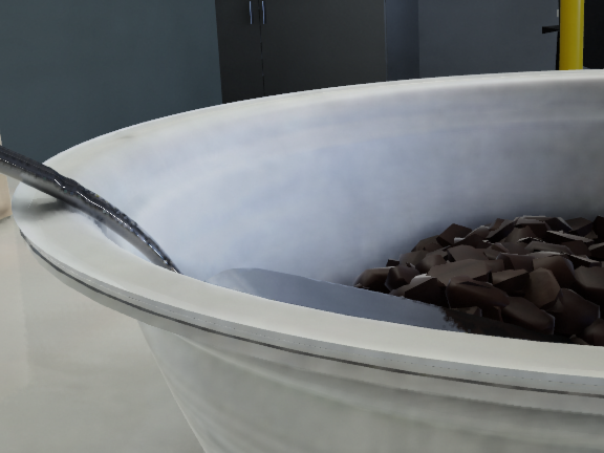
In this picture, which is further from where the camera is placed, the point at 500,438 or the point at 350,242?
the point at 350,242

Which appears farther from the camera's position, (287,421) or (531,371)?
(287,421)

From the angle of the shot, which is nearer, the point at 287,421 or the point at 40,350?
the point at 287,421

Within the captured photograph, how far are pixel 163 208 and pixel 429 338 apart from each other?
0.085 meters

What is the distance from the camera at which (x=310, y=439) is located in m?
0.081

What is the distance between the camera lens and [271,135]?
172 millimetres

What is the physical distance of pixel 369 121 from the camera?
18.5 cm

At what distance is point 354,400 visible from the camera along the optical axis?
2.90 inches

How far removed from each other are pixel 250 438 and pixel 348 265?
90mm

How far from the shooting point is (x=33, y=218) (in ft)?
0.328

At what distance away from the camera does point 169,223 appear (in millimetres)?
142

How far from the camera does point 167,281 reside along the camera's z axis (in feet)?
0.250

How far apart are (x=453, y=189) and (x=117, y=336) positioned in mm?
86

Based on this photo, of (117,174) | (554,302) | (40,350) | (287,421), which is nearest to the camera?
(287,421)

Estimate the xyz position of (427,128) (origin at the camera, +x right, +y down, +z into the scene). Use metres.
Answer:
(0.024, -0.019, 0.187)

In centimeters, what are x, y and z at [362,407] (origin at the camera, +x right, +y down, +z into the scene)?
(0.5, 1.4, 7.5)

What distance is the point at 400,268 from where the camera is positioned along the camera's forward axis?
6.37 inches

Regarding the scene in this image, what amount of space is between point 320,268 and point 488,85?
5.3cm

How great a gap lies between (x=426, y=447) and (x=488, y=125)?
0.410ft

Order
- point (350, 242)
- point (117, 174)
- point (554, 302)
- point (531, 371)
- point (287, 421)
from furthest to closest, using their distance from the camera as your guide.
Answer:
1. point (350, 242)
2. point (554, 302)
3. point (117, 174)
4. point (287, 421)
5. point (531, 371)

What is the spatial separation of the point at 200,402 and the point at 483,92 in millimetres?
116

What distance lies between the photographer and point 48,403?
0.619 ft

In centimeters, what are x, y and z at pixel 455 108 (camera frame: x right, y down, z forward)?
(3.0, -2.3, 19.0)
